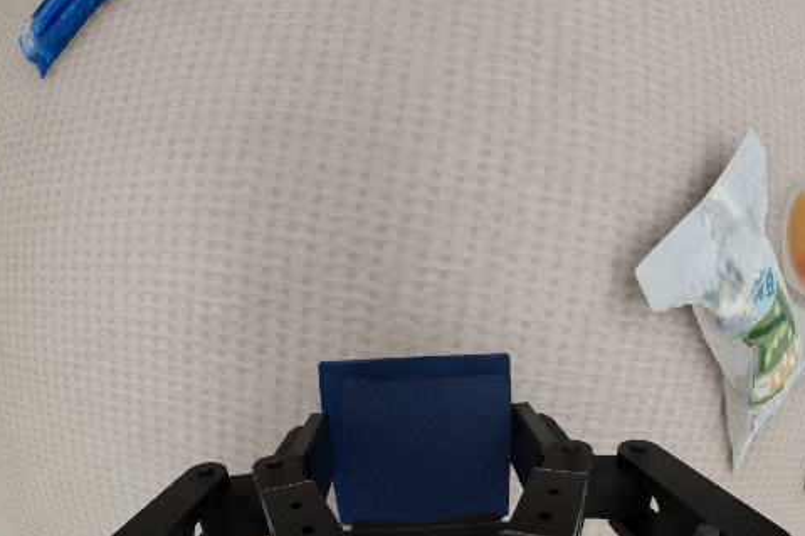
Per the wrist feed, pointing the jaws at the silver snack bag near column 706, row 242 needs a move up.
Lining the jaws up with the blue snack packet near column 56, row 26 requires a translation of 24.5 centimeters left and 23.0 centimeters up.
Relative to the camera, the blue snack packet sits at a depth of 15.6 centimeters.
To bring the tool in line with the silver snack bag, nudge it right.
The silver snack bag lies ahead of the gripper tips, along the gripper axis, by 4.4 centimeters.
